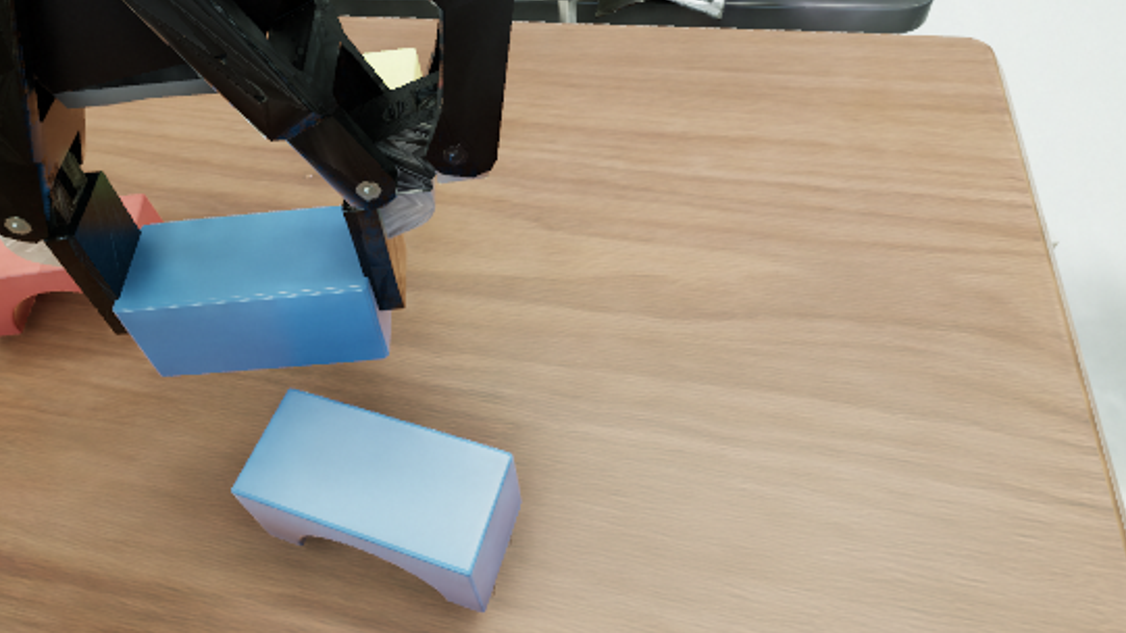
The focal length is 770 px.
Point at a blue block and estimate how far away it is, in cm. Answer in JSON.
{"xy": [198, 288], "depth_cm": 17.8}
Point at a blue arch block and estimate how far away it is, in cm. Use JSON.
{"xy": [311, 442], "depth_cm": 18.4}
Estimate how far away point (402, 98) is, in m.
0.15
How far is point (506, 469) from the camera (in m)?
0.17
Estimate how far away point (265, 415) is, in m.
0.23
